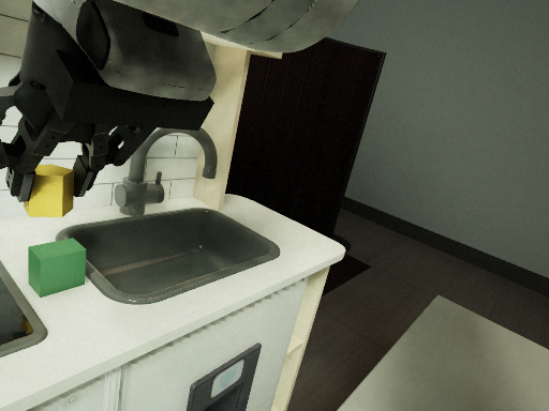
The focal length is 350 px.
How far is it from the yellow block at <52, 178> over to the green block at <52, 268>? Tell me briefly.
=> About 7.8 cm, straight-line.
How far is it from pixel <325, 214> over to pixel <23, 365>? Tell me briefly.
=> About 179.3 cm, straight-line.
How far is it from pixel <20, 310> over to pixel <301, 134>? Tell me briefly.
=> About 161.4 cm, straight-line.
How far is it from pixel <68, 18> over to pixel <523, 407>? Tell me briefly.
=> About 64.6 cm, straight-line.
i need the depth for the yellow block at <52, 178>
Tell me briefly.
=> 30.2 cm from the camera.
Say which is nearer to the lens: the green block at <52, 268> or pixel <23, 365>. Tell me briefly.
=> The closer one is pixel <23, 365>.
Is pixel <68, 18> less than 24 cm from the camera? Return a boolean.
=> true
